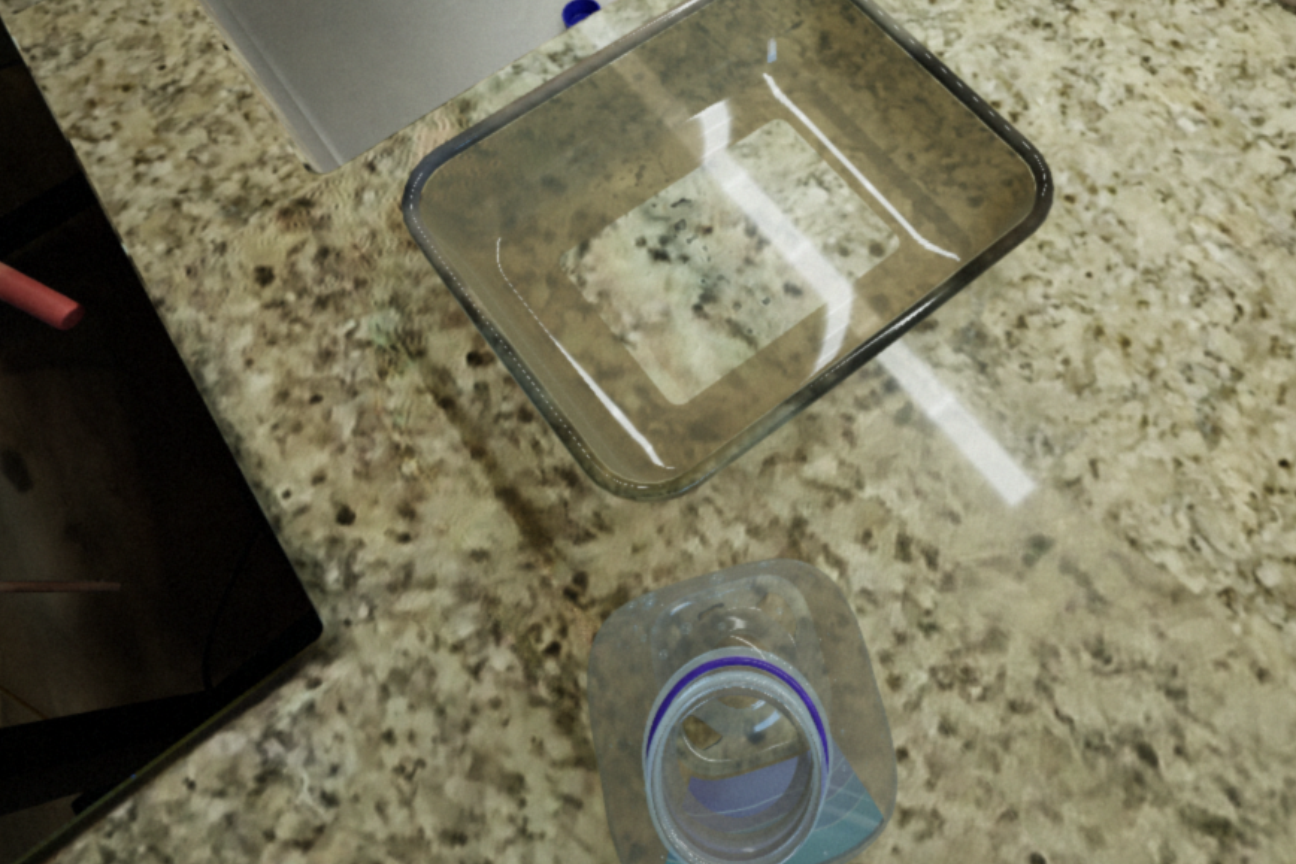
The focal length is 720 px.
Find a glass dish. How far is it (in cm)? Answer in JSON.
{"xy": [736, 72], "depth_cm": 35.7}
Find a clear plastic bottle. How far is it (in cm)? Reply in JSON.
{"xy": [807, 794], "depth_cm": 10.7}
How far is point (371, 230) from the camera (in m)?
0.334
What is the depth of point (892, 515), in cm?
29.0
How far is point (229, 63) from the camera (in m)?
0.367
